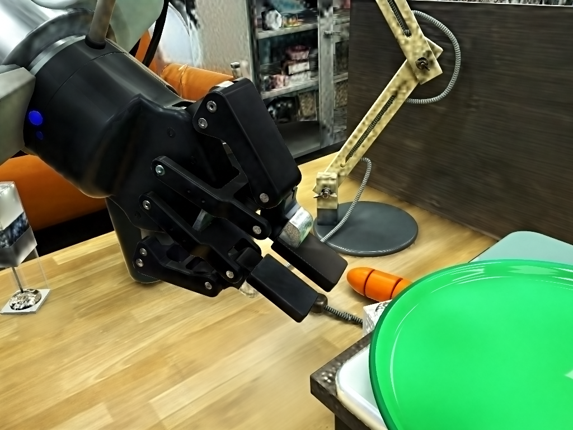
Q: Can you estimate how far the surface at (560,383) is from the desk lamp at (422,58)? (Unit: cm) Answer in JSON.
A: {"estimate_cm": 43.8}
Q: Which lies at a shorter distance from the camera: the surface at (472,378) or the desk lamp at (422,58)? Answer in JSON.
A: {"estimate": "surface at (472,378)"}
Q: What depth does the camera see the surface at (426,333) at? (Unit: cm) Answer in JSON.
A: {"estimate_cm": 25.0}
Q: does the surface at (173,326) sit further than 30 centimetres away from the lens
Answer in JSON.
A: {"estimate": true}
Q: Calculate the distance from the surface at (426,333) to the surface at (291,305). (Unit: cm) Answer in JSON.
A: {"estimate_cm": 7.1}
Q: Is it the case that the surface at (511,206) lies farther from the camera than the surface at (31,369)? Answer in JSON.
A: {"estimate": true}
